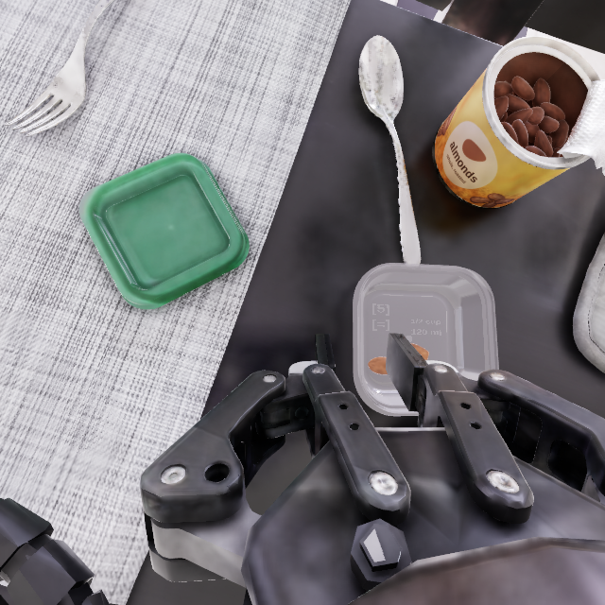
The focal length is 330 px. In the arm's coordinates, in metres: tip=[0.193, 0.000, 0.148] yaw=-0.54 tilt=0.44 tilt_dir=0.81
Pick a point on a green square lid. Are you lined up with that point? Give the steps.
Green square lid: at (154, 210)
Spot straight below the gripper: (334, 350)
Offset right in the image ≈ -0.123 m
Offset up in the image ≈ 0.092 m
Image right, in the arm's axes = (cos(yaw), sin(yaw)) = (cos(-0.54), sin(-0.54)) = (0.858, -0.514)
Image up, in the arm's axes = (-sin(yaw), cos(yaw)) = (0.514, 0.858)
Move = offset right × image right + offset up × image up = -0.123 × (0.858, -0.514) + 0.092 × (0.514, 0.858) = (-0.058, 0.142) m
Target = tip + move = (0.193, 0.000) + (-0.058, 0.142) = (0.135, 0.142) m
Length of the move = √((-0.058)² + 0.142²) = 0.153 m
Lined up (within 0.02 m)? 0.153 ≥ 0.02, so no
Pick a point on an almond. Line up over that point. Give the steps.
Almond: at (541, 91)
Spot straight below the gripper: (334, 350)
Offset right in the image ≈ 0.137 m
Offset up in the image ≈ 0.176 m
Image right, in the arm's axes = (cos(yaw), sin(yaw)) = (cos(-0.54), sin(-0.54)) = (0.858, -0.514)
Image up, in the arm's axes = (-sin(yaw), cos(yaw)) = (0.514, 0.858)
Move = offset right × image right + offset up × image up = 0.137 × (0.858, -0.514) + 0.176 × (0.514, 0.858) = (0.208, 0.081) m
Target = tip + move = (0.193, 0.000) + (0.208, 0.081) = (0.401, 0.081) m
Length of the move = √(0.208² + 0.081²) = 0.223 m
Lined up before the move (within 0.02 m)? 0.223 ≥ 0.02, so no
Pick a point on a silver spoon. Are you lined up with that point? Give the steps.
Silver spoon: at (380, 69)
Spot straight below the gripper: (334, 350)
Offset right in the image ≈ 0.037 m
Offset up in the image ≈ 0.213 m
Image right, in the arm's axes = (cos(yaw), sin(yaw)) = (cos(-0.54), sin(-0.54)) = (0.858, -0.514)
Image up, in the arm's axes = (-sin(yaw), cos(yaw)) = (0.514, 0.858)
Move = offset right × image right + offset up × image up = 0.037 × (0.858, -0.514) + 0.213 × (0.514, 0.858) = (0.141, 0.164) m
Target = tip + move = (0.193, 0.000) + (0.141, 0.164) = (0.334, 0.164) m
Length of the move = √(0.141² + 0.164²) = 0.216 m
Lined up (within 0.02 m)? 0.216 ≥ 0.02, so no
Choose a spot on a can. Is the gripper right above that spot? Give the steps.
Can: at (485, 158)
Spot straight below the gripper: (334, 350)
Offset right in the image ≈ 0.089 m
Offset up in the image ≈ 0.121 m
Image right, in the arm's axes = (cos(yaw), sin(yaw)) = (cos(-0.54), sin(-0.54)) = (0.858, -0.514)
Image up, in the arm's axes = (-sin(yaw), cos(yaw)) = (0.514, 0.858)
Move = offset right × image right + offset up × image up = 0.089 × (0.858, -0.514) + 0.121 × (0.514, 0.858) = (0.139, 0.058) m
Target = tip + move = (0.193, 0.000) + (0.139, 0.058) = (0.332, 0.058) m
Length of the move = √(0.139² + 0.058²) = 0.151 m
Lined up (within 0.02 m)? 0.151 ≥ 0.02, so no
